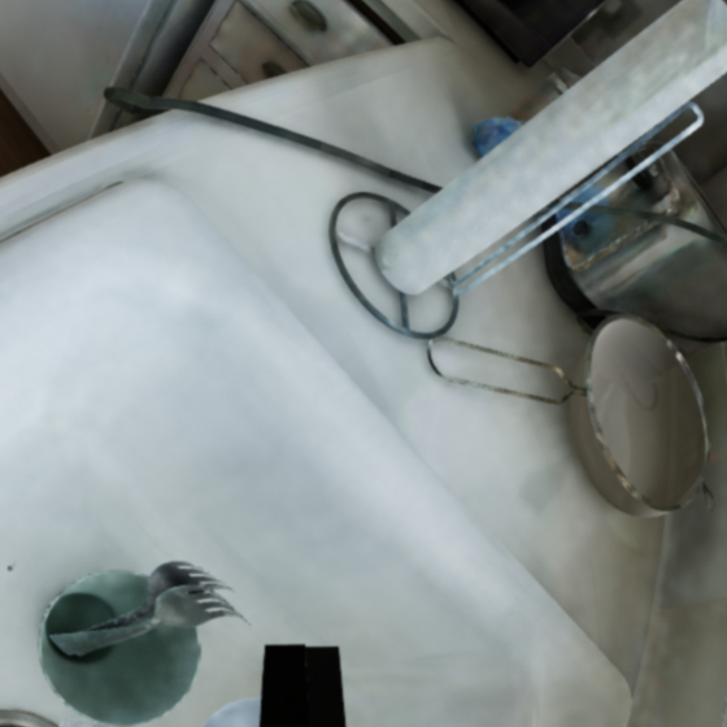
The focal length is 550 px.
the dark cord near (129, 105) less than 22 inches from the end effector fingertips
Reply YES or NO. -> YES.
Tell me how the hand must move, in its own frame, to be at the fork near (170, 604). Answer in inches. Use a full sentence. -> It's 2.5 inches to the left, 4.8 inches down and 6.1 inches forward in the gripper's frame.
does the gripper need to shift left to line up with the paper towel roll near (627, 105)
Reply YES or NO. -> NO.
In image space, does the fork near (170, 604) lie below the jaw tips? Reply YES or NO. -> NO.
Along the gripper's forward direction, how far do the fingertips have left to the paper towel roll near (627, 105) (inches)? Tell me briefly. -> I'd say 7.3 inches.
